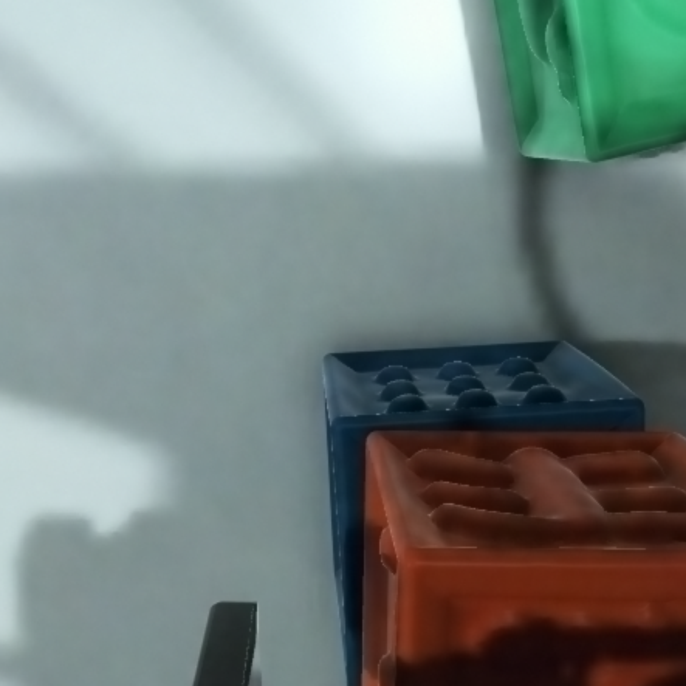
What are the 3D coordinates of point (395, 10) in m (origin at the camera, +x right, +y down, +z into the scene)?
(0.011, -0.068, 0.218)

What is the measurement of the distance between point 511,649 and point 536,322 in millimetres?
111

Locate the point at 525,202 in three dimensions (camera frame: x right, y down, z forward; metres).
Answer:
(0.039, -0.030, 0.226)

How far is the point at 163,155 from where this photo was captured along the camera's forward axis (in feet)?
0.728

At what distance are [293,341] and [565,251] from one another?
0.204ft

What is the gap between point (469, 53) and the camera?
0.721 ft

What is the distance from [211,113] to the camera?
22.0 centimetres

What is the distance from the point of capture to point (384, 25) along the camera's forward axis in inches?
8.59

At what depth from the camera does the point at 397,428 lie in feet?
0.585

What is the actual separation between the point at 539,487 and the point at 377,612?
4.3 cm

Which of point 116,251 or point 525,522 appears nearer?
point 525,522

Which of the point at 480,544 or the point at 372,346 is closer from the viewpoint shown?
the point at 480,544

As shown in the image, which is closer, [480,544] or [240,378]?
[480,544]

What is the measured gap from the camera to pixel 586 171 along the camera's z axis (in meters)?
0.225

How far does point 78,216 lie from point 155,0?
4.8cm

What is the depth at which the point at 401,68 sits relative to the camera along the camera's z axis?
22.0cm

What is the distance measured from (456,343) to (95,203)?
3.31 inches

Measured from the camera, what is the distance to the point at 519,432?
0.178 meters

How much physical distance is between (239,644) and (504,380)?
0.095 metres

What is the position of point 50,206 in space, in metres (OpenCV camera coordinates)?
(-0.063, -0.029, 0.223)

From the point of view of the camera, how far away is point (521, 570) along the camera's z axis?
4.98 inches
